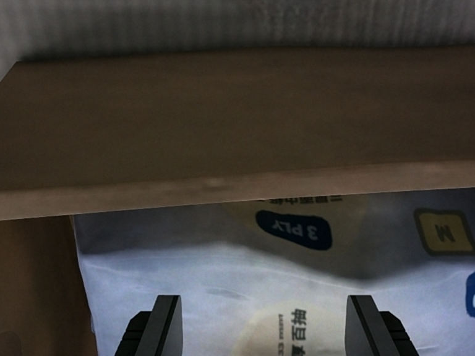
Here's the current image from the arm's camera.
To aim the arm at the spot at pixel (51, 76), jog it 9.9cm left and 6.9cm up.
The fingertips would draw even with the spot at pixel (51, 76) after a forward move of 10.3cm.
